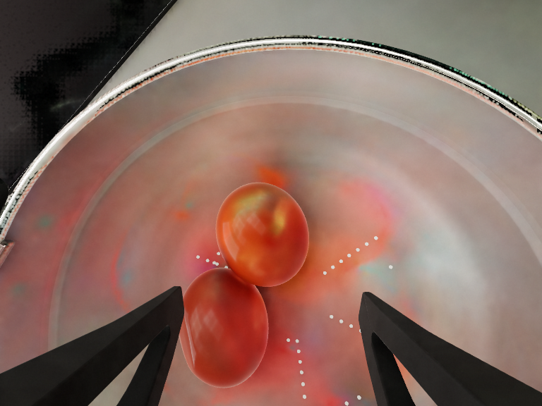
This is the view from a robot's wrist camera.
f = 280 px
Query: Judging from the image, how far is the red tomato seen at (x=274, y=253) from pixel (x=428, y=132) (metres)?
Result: 0.088 m.
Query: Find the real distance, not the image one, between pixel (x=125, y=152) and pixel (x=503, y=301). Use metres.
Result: 0.191 m.
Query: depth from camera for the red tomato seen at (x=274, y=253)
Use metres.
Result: 0.145 m.
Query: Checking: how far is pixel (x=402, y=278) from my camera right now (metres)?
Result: 0.179 m.
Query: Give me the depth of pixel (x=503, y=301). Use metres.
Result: 0.133 m.
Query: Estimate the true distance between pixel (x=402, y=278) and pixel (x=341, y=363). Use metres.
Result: 0.070 m.
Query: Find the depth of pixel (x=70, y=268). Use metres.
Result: 0.139 m.
